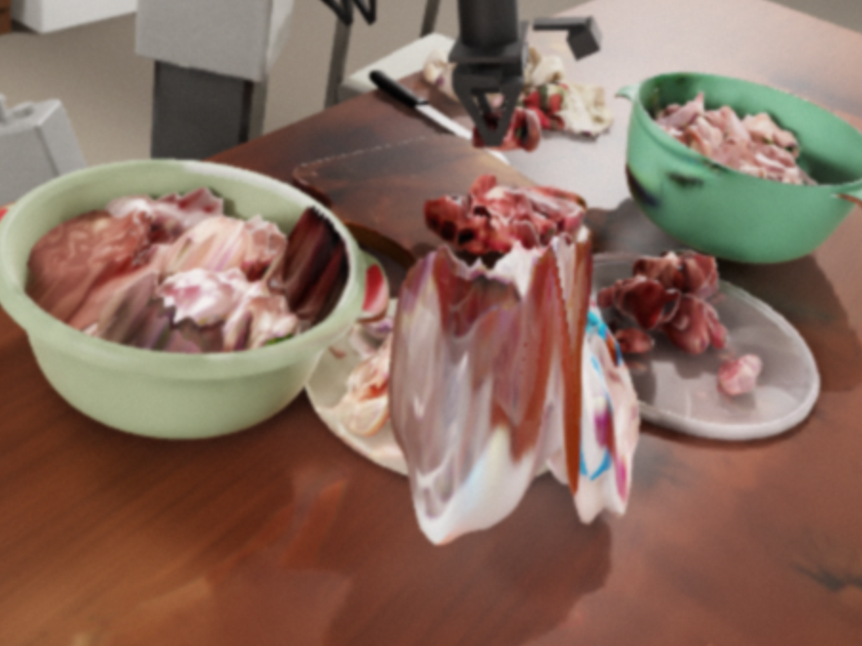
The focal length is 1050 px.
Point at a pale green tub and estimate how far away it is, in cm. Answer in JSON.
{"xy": [277, 380], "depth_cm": 77.0}
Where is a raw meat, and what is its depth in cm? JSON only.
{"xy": [248, 250], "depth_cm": 81.8}
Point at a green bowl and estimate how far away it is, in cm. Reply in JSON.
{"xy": [775, 227], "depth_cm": 109.5}
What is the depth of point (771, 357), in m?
1.03
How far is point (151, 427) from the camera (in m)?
0.76
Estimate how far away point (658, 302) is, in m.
0.95
